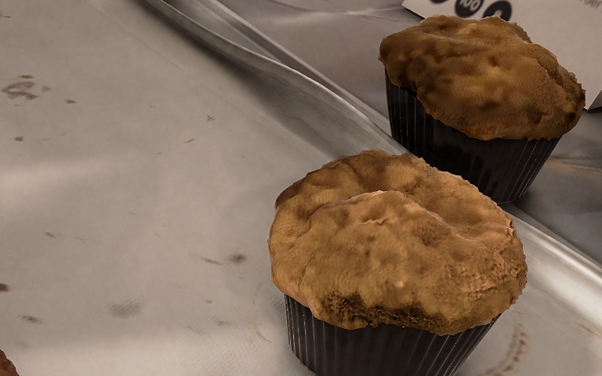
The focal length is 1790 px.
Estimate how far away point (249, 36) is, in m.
0.734
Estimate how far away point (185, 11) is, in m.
0.747
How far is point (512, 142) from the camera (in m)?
0.610
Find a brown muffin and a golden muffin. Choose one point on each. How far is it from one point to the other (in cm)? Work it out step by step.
Brown muffin: pixel (415, 271), depth ≈ 47.8 cm
Golden muffin: pixel (491, 103), depth ≈ 59.7 cm
Offset across the image ≈ 6.0 cm
Depth offset = 59.7 − 47.8 = 11.9 cm
Total distance = √(offset across the image² + depth offset²) = √(6.0² + 11.9²) = 13.3 cm
